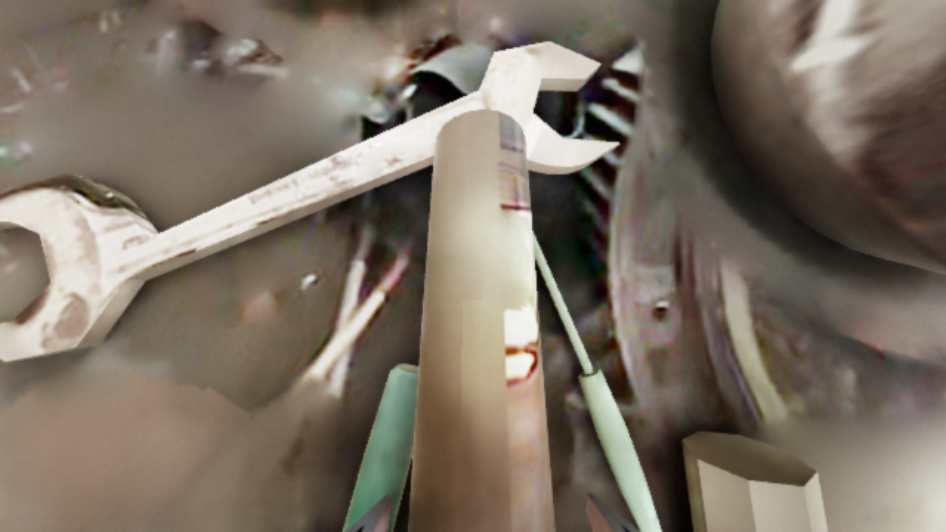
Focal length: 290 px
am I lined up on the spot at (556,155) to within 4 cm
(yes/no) No.
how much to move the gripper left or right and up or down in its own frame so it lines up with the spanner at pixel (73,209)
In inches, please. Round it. 6 in to the left, 3 in up.
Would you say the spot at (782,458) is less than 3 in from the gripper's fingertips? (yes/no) No.
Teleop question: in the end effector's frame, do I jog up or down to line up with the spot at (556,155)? Up.
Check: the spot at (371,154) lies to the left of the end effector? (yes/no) Yes.
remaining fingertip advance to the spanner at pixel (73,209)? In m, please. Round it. Roughly 0.04 m.
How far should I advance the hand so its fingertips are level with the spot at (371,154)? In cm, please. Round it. Roughly 5 cm.
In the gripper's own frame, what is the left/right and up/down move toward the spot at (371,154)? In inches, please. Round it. 2 in to the left, 4 in up.
